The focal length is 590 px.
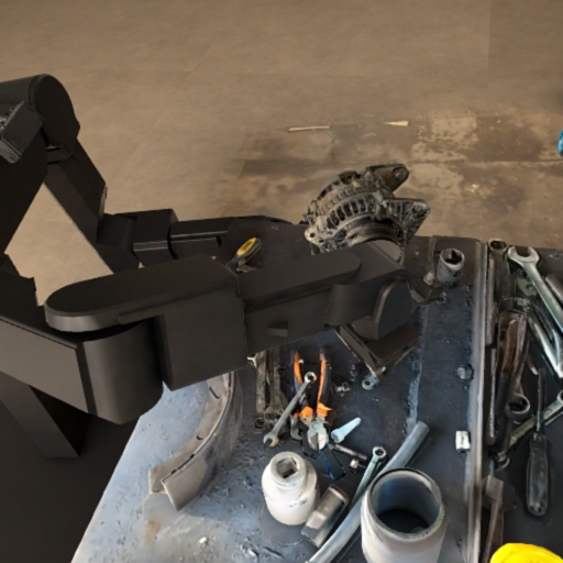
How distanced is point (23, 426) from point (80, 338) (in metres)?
0.886

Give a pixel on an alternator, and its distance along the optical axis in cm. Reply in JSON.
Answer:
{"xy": [341, 207], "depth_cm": 82.9}

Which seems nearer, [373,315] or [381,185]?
[373,315]

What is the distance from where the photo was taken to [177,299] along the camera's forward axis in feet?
1.705

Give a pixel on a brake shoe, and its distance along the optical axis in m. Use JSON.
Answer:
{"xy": [191, 476], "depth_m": 0.704}

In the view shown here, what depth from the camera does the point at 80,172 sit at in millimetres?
1094

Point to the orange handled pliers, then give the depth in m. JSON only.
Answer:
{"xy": [322, 424], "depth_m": 0.776}

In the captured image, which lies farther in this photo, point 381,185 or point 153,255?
point 153,255

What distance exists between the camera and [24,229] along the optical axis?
2353 millimetres

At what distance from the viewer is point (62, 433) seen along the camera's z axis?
4.143ft

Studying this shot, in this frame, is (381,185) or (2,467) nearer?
(381,185)

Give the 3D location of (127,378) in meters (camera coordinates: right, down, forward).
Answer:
(-0.132, 0.083, 0.508)

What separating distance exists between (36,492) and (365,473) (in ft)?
2.867

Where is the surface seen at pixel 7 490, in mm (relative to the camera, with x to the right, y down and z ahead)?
(-599, 457, 1298)

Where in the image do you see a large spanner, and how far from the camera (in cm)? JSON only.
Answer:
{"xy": [533, 258], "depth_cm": 94.5}

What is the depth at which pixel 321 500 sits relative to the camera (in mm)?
689

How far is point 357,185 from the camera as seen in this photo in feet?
2.798

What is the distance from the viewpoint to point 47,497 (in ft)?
4.190

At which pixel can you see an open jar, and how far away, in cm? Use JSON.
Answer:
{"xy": [398, 492], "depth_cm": 65.7}

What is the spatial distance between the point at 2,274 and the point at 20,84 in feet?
1.550

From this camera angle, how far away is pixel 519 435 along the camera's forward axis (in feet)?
2.442

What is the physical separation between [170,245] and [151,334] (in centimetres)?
75.6

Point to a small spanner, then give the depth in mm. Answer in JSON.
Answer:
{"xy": [274, 438], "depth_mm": 772}
